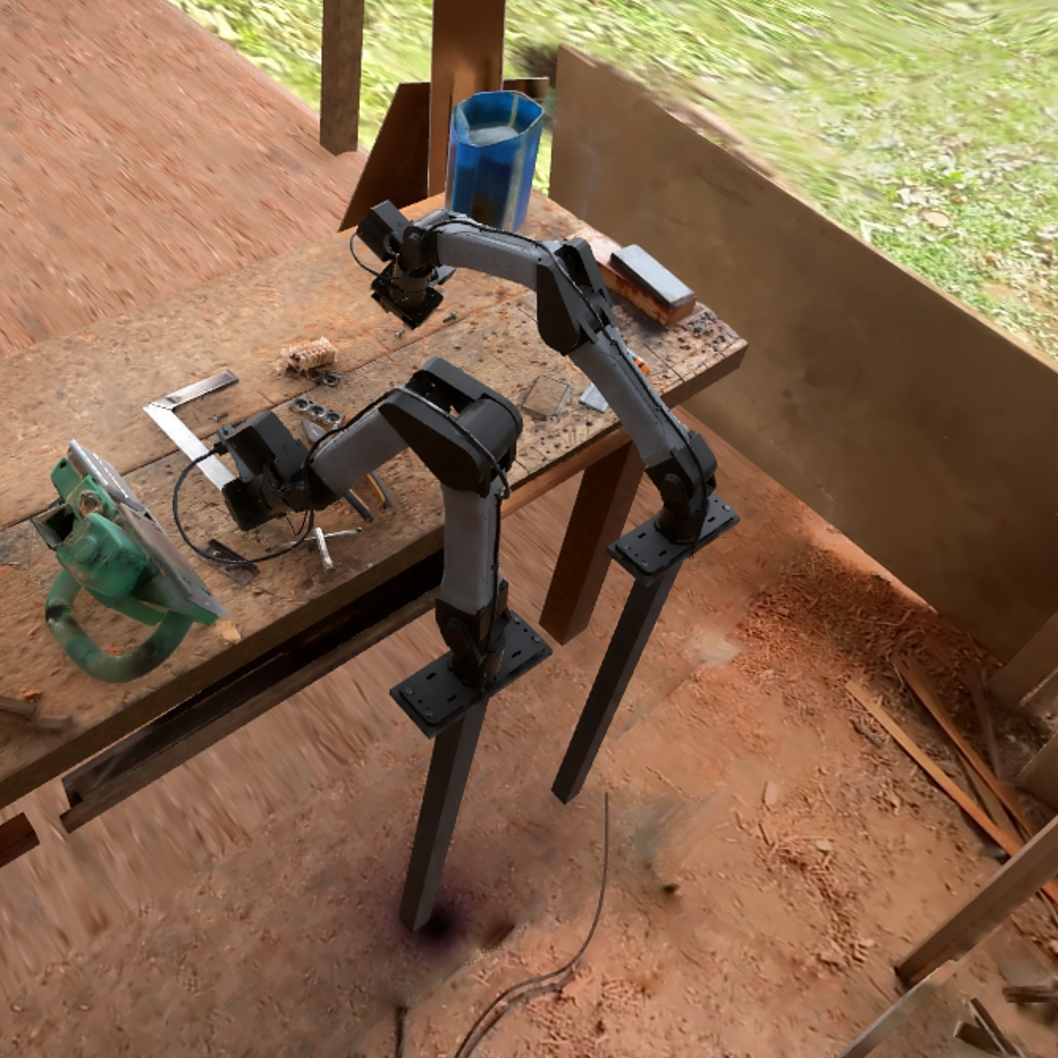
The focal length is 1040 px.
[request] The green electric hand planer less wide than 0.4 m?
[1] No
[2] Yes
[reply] [2]
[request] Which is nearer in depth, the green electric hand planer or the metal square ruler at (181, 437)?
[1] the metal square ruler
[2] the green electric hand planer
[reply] [2]
